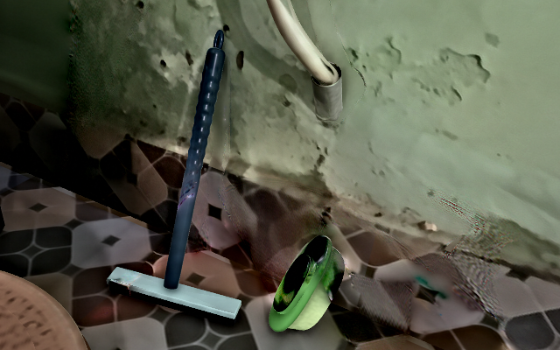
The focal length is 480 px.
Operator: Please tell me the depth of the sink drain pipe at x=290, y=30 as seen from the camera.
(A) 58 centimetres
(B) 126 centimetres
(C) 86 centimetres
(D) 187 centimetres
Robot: (A) 58 centimetres
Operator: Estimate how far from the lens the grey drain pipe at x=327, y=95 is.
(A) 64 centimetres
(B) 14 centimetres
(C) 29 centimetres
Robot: (A) 64 centimetres
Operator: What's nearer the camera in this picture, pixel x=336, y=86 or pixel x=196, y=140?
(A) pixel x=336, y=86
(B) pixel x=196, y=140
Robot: (A) pixel x=336, y=86
